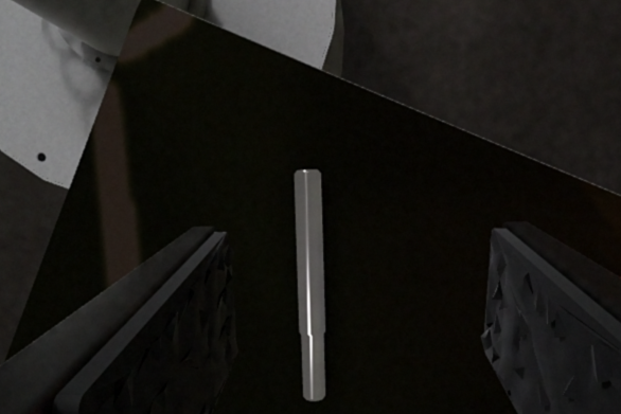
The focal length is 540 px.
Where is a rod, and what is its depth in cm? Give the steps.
Location: (306, 235)
Opposite edges: (307, 169), (314, 401)
Size in pixels = sqrt((314 - 307)**2 + (401 - 169)**2) = 232 px
Actual size ~ 8.4 cm
Depth = focal length * actual size / size in pixels = 540 * 8.4 / 232 = 19.6 cm
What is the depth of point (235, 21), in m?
0.651
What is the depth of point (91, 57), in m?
0.652
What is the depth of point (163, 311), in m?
0.057
